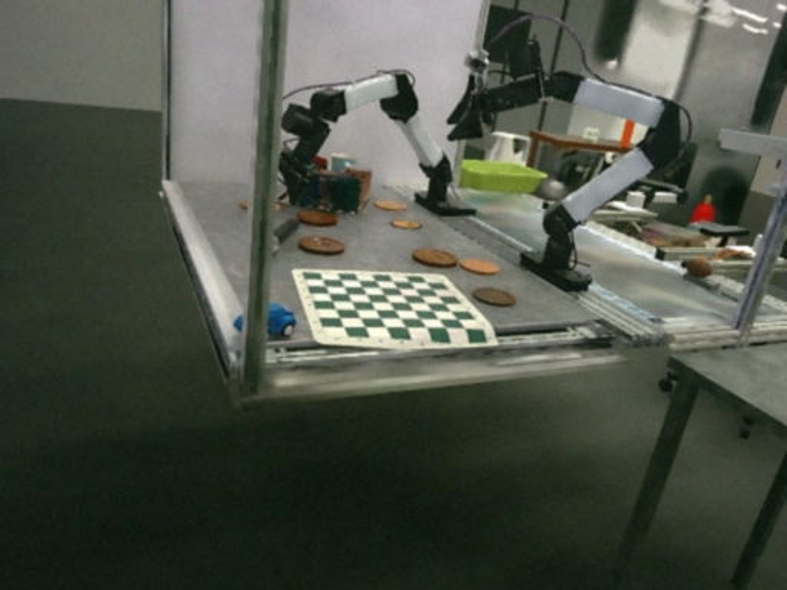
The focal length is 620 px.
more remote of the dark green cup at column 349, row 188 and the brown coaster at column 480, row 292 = the dark green cup
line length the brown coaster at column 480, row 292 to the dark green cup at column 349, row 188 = 2 feet
